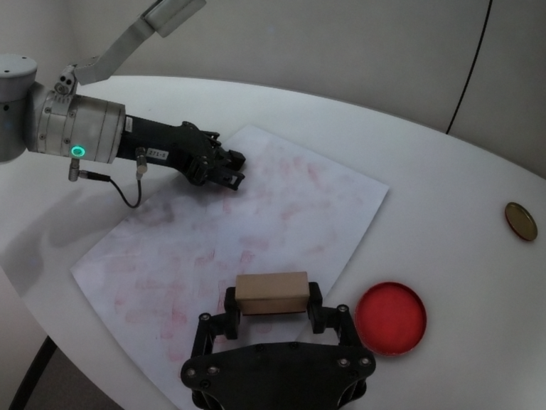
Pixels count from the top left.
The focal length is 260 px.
What's the camera depth reading for the tan rectangular block located at x=288, y=292?
[a] 15.2 centimeters
[b] 4.6 centimeters
[c] 8.4 centimeters
[d] 2.6 centimeters
-> [a]
From where this photo was taken, how far away is the surface at x=275, y=31?
[a] 38.3 centimeters
[b] 18.8 centimeters
-> [a]
So how far away from us is the gold round lid located at x=516, y=218 in this picture?
[a] 38.4 centimeters
[b] 25.4 centimeters
-> [b]
What's the straight distance from the gold round lid located at x=516, y=218 over to the tan rectangular block located at x=288, y=292?
[a] 84.3 centimeters
[b] 34.7 centimeters
[c] 54.1 centimeters
[d] 131.5 centimeters
-> [b]
please estimate depth for the surface at x=260, y=194
[a] 15.5 centimeters
[b] 8.7 centimeters
[c] 49.5 centimeters
[d] 27.7 centimeters
-> [d]
So how far away from us is the surface at x=146, y=49 in this picture?
[a] 26.5 centimeters
[b] 7.5 centimeters
[c] 14.1 centimeters
[d] 49.8 centimeters
-> [d]
Camera-to-surface at x=402, y=352 range?
[a] 32.5 centimeters
[b] 7.9 centimeters
[c] 16.0 centimeters
[d] 66.0 centimeters
-> [c]
